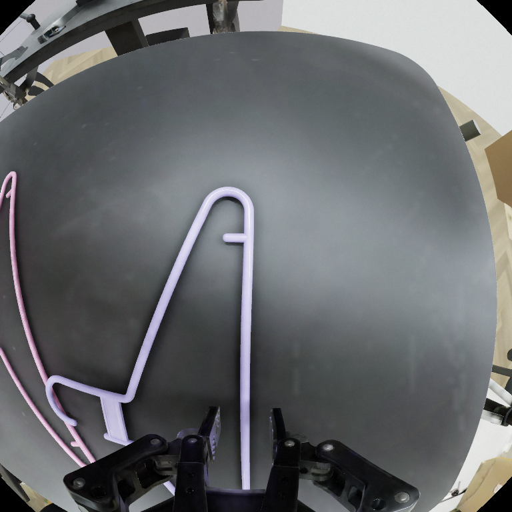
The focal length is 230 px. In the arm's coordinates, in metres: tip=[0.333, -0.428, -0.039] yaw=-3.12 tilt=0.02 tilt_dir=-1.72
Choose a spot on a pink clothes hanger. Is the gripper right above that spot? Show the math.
Pink clothes hanger: pixel (31, 343)
Spot straight below the gripper: (245, 409)
Error right in the picture ~ -0.222 m
Error up in the picture ~ 0.023 m
Picture right, in the arm's axes = (cos(yaw), sin(yaw)) = (cos(-3.12), sin(-3.12)) = (-1.000, -0.022)
Picture up, in the arm's axes = (-sin(yaw), cos(yaw)) = (0.022, -1.000)
Move = error right * picture right + error up * picture up = -0.222 * (-1.000, -0.022) + 0.023 * (0.022, -1.000) = (0.223, -0.018) m
Target = tip + move = (0.333, -0.428) + (0.223, -0.018) = (0.556, -0.446) m
Length of the move = sqrt(0.223**2 + (-0.018)**2) = 0.224 m
Lined up (within 0.02 m)? 0.224 >= 0.02, so no
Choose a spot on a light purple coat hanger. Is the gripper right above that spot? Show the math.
Light purple coat hanger: pixel (121, 437)
Spot straight below the gripper: (245, 409)
Error right in the picture ~ -0.109 m
Error up in the picture ~ -0.047 m
Picture right, in the arm's axes = (cos(yaw), sin(yaw)) = (cos(-3.12), sin(-3.12)) = (-1.000, -0.022)
Picture up, in the arm's axes = (-sin(yaw), cos(yaw)) = (0.022, -1.000)
Move = error right * picture right + error up * picture up = -0.109 * (-1.000, -0.022) + (-0.047) * (0.022, -1.000) = (0.108, 0.049) m
Target = tip + move = (0.333, -0.428) + (0.108, 0.049) = (0.441, -0.379) m
Length of the move = sqrt(0.108**2 + 0.049**2) = 0.119 m
Lined up (within 0.02 m)? 0.119 >= 0.02, so no
